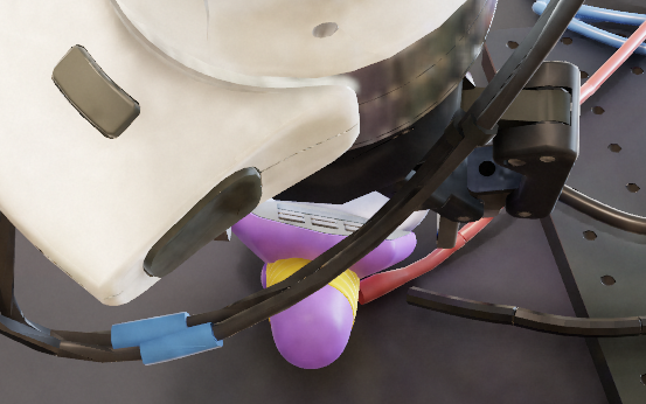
What's the length of the vector from the point at <46, 119> to the point at <159, 349> in mm?
104 mm.
Estimate the distance from the camera to the point at <46, 119>. Measure in mm.
328 mm.
Tell me if the point at <613, 264> is beyond 1400 mm from the camera.
No.
